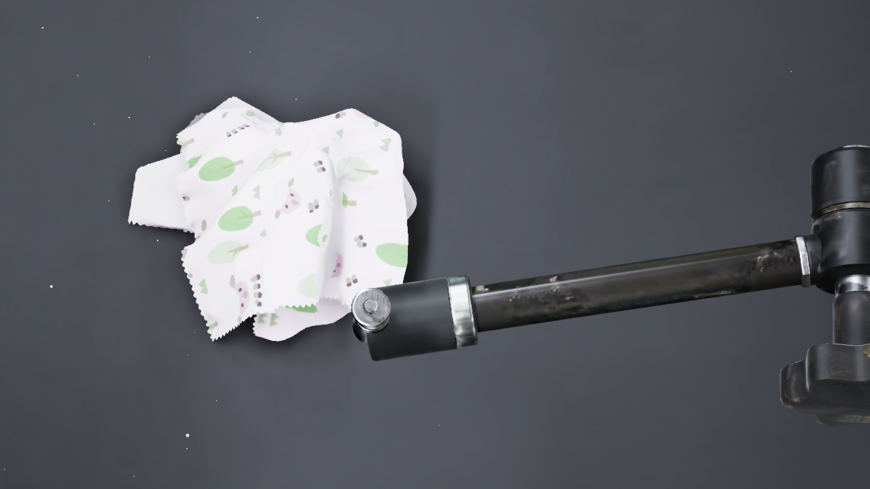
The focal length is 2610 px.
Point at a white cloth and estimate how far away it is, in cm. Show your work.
Location: (277, 234)
Edges: (182, 265), (401, 141)
Span in the image = sqrt((401 - 182)^2 + (265 - 141)^2) = 252 px
Actual span ≈ 12.9 cm
Depth = focal length * actual span / span in the image = 2610 * 12.9 / 252 = 133.6 cm
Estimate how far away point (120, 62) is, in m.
1.385
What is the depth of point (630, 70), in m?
1.391
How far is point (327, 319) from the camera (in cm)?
134.4
